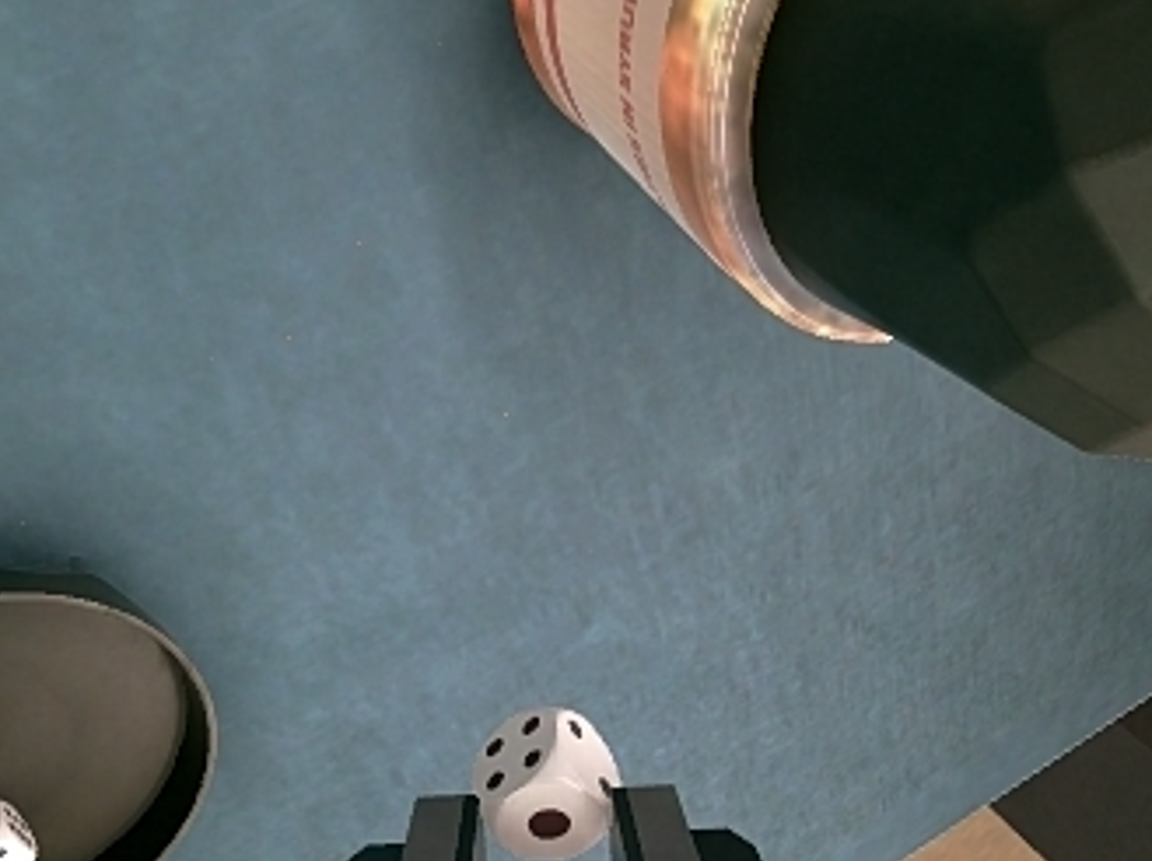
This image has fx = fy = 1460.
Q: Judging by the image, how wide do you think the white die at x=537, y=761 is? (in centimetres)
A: It measures about 1.6 centimeters.
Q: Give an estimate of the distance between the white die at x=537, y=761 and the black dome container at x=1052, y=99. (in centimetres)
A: 8.5 centimeters
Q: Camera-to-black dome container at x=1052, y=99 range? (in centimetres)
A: Around 14.9 centimeters.
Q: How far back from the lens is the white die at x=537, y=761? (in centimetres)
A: Its depth is about 14.7 centimeters.
